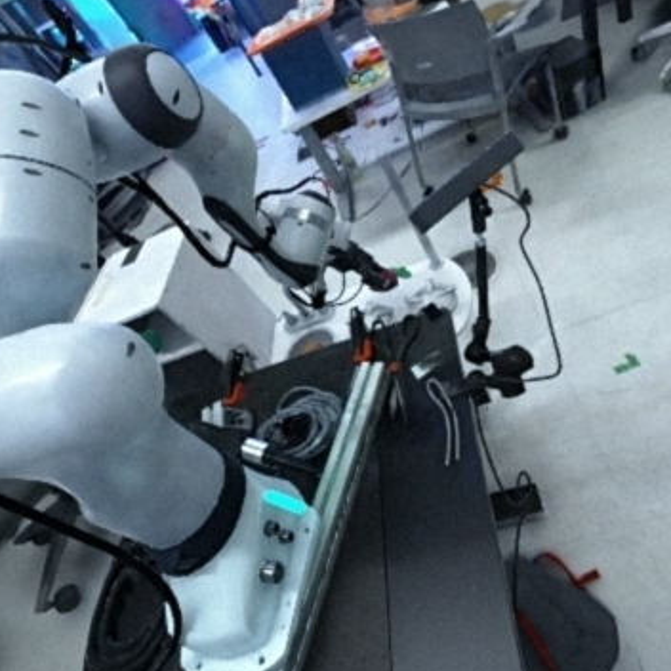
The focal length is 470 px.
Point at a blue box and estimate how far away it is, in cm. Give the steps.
Pixel: (298, 60)
Edges: (276, 83), (339, 51)
Apparent size = √((339 - 276)² + (83 - 51)²) = 71 px
Actual size ≈ 31.0 cm
Distance from the camera = focal length × actual size / apparent size = 470 × 31.0 / 71 = 205.2 cm
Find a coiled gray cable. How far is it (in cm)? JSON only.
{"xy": [321, 406], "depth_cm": 73.7}
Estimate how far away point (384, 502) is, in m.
0.63
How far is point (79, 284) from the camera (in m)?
0.42
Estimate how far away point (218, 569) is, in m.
0.48
